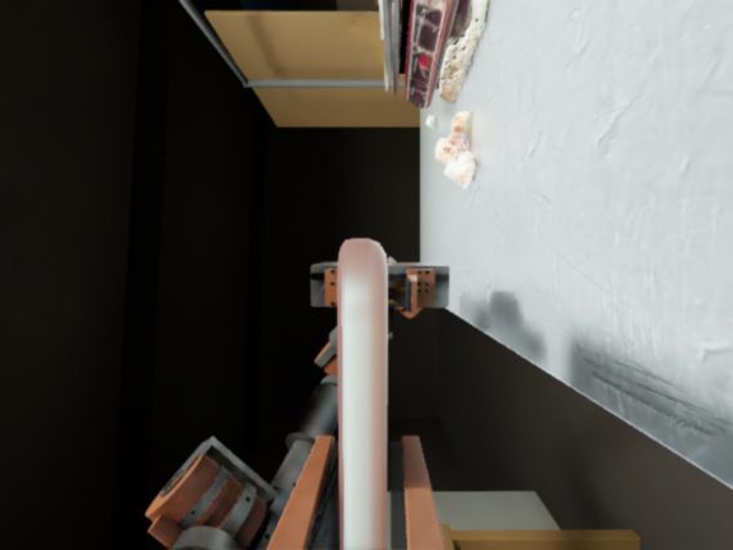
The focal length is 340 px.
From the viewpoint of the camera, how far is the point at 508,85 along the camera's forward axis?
40.5 cm

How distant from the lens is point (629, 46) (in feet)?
0.641

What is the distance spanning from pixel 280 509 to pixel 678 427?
519 millimetres

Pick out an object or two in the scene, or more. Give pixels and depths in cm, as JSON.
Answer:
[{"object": "raw meat scraps", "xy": [460, 168], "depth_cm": 56.8}]

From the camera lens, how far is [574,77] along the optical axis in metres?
0.256

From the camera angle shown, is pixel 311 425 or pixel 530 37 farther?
pixel 311 425

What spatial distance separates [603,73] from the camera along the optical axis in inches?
8.66

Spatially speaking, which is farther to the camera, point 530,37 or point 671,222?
point 530,37

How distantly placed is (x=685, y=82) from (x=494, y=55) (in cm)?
37.1

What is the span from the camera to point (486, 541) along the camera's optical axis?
1.299 m

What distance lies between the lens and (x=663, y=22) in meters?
0.169

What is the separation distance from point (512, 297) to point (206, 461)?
45.2 centimetres

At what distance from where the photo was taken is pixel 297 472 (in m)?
0.553

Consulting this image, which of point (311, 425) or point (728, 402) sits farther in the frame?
point (311, 425)

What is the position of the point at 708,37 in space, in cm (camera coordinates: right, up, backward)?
(16.0, 11.0, -14.4)

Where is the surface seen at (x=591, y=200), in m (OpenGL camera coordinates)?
(0.167, 0.054, -0.235)

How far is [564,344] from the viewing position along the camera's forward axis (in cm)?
27.2

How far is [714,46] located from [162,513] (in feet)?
2.042
